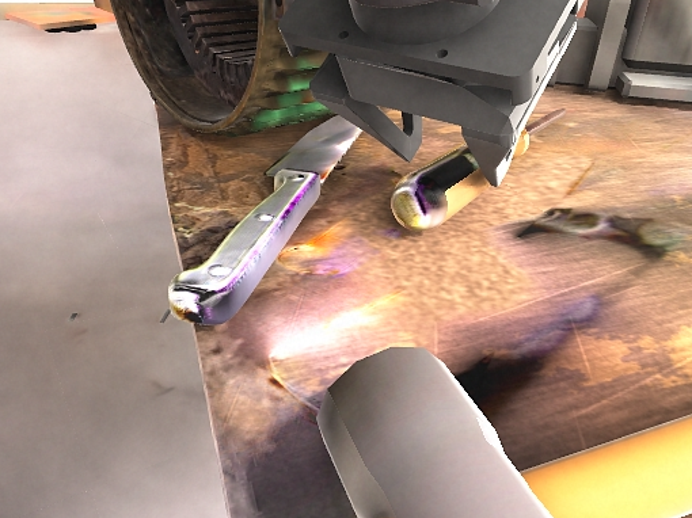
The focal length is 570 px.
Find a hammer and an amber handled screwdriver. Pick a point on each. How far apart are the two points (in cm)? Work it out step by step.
Hammer: pixel (399, 477), depth ≈ 11.0 cm
Amber handled screwdriver: pixel (438, 191), depth ≈ 24.8 cm
Difference across the image ≈ 8.1 cm
Depth difference = 24.8 - 11.0 = 13.8 cm
Straight-line distance = sqrt(difference across the image^2 + depth difference^2) = sqrt(8.1^2 + 13.8^2) = 16.0 cm
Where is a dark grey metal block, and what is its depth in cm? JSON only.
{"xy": [689, 27], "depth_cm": 46.3}
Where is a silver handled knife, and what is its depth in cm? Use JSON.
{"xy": [307, 166], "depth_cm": 30.6}
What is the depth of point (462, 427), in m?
0.116
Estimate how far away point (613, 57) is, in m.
0.475
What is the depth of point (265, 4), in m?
0.268
